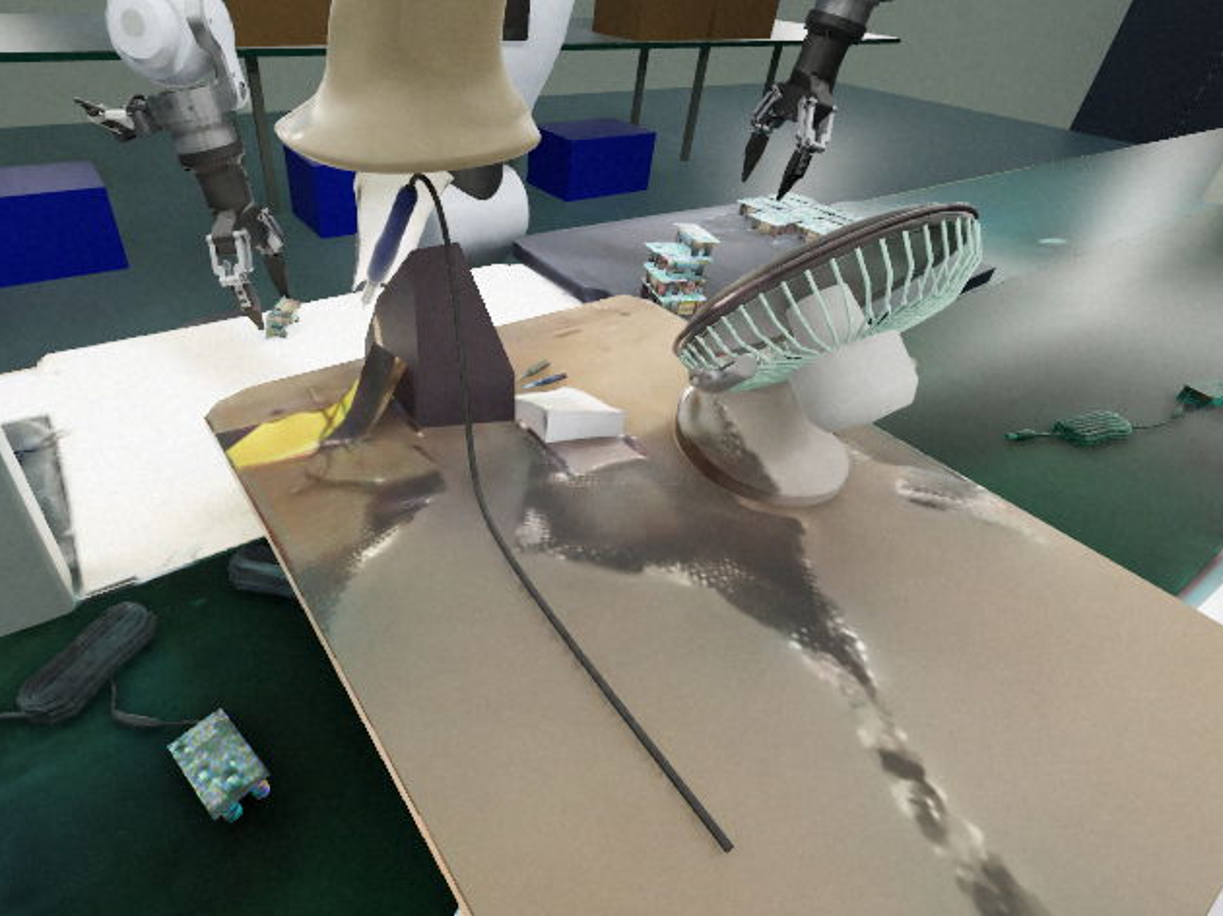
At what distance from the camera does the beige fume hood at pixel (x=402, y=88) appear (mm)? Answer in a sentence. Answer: The beige fume hood at pixel (x=402, y=88) has a depth from the camera of 423 millimeters.
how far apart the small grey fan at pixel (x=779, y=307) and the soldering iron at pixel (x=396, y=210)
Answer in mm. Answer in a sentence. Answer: Measured point to point, the small grey fan at pixel (x=779, y=307) and the soldering iron at pixel (x=396, y=210) are 296 millimeters apart.
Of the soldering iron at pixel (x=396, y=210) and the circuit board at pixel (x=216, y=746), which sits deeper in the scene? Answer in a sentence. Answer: Given the soldering iron at pixel (x=396, y=210) and the circuit board at pixel (x=216, y=746), the farther one from the lens is the soldering iron.
